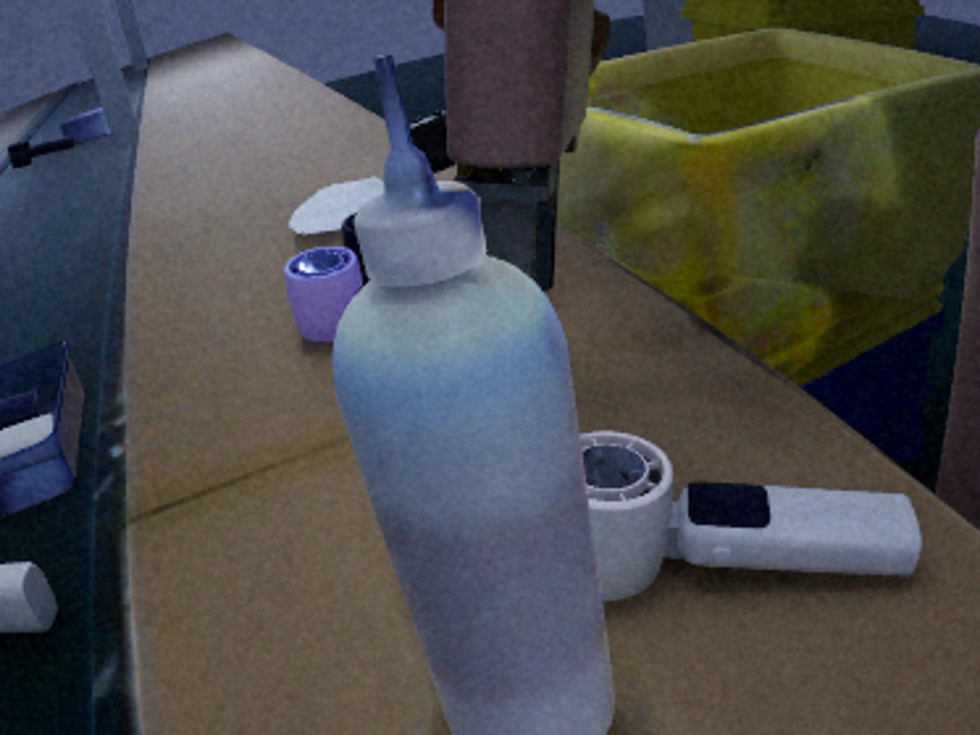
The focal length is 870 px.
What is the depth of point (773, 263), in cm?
99.2
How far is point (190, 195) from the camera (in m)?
1.06
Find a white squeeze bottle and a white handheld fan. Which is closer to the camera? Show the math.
White squeeze bottle: at (490, 542), depth ≈ 22.9 cm
White handheld fan: at (616, 494), depth ≈ 34.0 cm
Depths: 22.9 < 34.0
Answer: white squeeze bottle
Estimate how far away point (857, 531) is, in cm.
33.7
